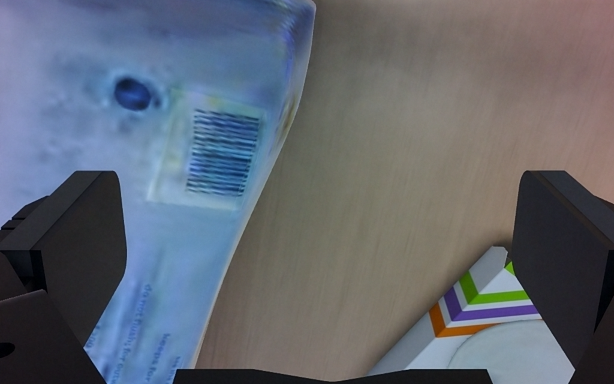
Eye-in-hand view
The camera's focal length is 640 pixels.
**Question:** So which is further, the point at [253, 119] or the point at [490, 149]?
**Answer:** The point at [490, 149]

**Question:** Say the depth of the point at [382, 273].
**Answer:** 31.3 centimeters

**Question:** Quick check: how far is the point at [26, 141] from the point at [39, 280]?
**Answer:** 11.2 centimeters

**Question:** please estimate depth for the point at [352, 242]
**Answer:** 30.8 centimeters

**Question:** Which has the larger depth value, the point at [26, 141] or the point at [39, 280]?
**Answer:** The point at [26, 141]

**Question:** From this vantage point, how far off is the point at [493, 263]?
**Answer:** 29.2 centimeters

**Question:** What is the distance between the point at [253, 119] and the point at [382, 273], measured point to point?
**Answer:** 14.7 centimeters

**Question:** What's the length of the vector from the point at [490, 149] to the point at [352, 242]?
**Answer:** 7.7 centimeters

